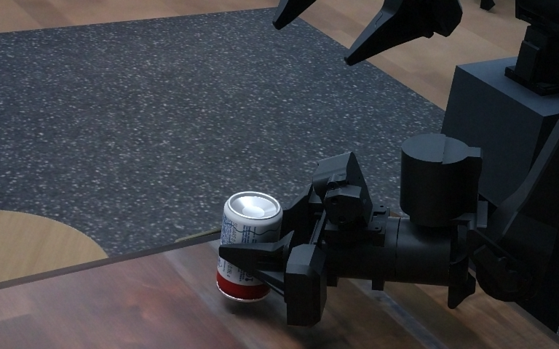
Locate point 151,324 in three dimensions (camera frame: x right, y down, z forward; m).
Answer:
(-0.115, 0.135, 0.972)

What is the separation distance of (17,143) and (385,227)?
1922 mm

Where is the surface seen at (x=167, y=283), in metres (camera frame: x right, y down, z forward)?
(-0.106, 0.104, 1.032)

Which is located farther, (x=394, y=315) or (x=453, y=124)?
(x=453, y=124)

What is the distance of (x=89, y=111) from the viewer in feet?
9.562

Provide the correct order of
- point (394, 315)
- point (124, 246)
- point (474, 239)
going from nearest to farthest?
1. point (474, 239)
2. point (394, 315)
3. point (124, 246)

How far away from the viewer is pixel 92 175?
2.611 meters

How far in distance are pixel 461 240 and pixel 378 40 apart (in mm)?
192

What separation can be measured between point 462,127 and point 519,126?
3.51 inches

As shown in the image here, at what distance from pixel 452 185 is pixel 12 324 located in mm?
398

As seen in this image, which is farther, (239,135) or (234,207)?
(239,135)

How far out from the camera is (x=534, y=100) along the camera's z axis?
3.882 ft

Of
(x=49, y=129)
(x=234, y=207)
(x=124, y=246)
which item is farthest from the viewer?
(x=49, y=129)

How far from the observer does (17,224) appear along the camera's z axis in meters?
1.541

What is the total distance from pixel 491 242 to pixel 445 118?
0.400 metres

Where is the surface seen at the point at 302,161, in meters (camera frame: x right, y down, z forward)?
(0.060, -0.035, 2.826)

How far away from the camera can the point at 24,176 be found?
256.4 cm

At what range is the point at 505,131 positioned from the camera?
1198 millimetres

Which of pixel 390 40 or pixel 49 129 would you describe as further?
pixel 49 129

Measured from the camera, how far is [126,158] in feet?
8.885

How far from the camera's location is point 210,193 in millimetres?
2613

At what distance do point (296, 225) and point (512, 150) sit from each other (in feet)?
1.033

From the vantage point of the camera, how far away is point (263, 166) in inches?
109.15
